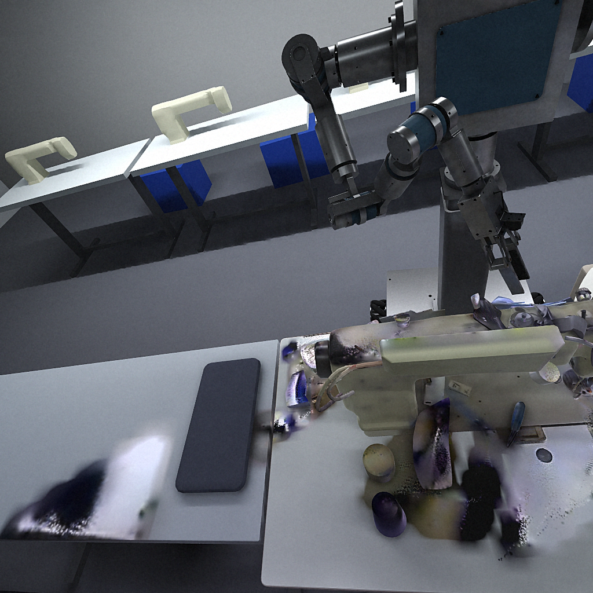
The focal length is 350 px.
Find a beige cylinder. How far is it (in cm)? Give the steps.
Pixel: (380, 455)
Edges: (364, 468), (394, 458)
Apparent size = sqrt((394 - 364)^2 + (468 - 458)^2) = 32 px
Actual size: about 5.9 cm
Depth = focal length * actual size / apparent size = 350 * 5.9 / 32 = 64.5 cm
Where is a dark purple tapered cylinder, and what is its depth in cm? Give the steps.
Pixel: (383, 511)
Edges: (377, 493), (398, 535)
Apparent size = sqrt((398 - 377)^2 + (535 - 493)^2) = 47 px
Actual size: about 8.2 cm
Depth = focal length * actual size / apparent size = 350 * 8.2 / 47 = 61.1 cm
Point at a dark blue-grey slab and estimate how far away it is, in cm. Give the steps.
Pixel: (227, 431)
Edges: (209, 492), (226, 360)
Apparent size = sqrt((226 - 209)^2 + (492 - 360)^2) = 133 px
Actual size: about 32.3 cm
Depth = focal length * actual size / apparent size = 350 * 32.3 / 133 = 85.0 cm
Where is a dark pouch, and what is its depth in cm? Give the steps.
Pixel: (427, 437)
Edges: (430, 406), (433, 489)
Apparent size = sqrt((433 - 430)^2 + (489 - 406)^2) = 83 px
Actual size: about 15.8 cm
Depth = focal length * actual size / apparent size = 350 * 15.8 / 83 = 66.6 cm
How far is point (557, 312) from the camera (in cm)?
57.4
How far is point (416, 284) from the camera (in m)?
1.549
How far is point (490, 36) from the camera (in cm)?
64.7
